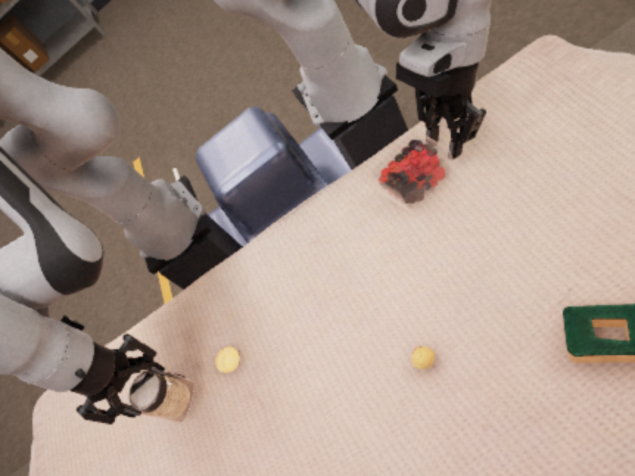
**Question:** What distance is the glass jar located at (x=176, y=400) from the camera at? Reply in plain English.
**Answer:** Estimated at 805 millimetres.

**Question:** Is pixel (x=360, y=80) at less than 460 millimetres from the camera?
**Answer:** no

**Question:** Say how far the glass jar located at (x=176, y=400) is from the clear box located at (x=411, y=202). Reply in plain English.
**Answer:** Roughly 526 millimetres.

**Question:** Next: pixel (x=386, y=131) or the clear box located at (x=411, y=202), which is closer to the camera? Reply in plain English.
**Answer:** The nearer one is the clear box located at (x=411, y=202).

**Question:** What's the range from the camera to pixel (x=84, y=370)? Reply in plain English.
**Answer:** 643 millimetres or so.

